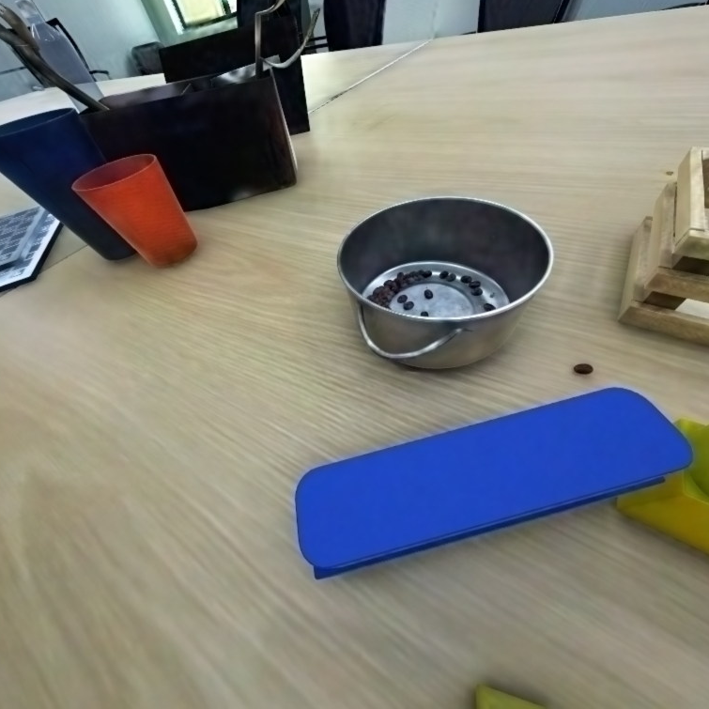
**Question:** What's the length of the vector from the orange cup at x=159, y=222 to the long blue toy block at x=590, y=461 in centimeters? Just the number.
**Answer:** 35.3

**Question:** Please estimate how far the blue cup at x=51, y=155 lies from the metal pot at x=485, y=253. (in centimeters) Just the number.
**Answer:** 37.3

**Question:** How wide should I open the fingers to get around the long blue toy block at x=590, y=461 in centimeters? Just the number.
**Answer:** 3.7

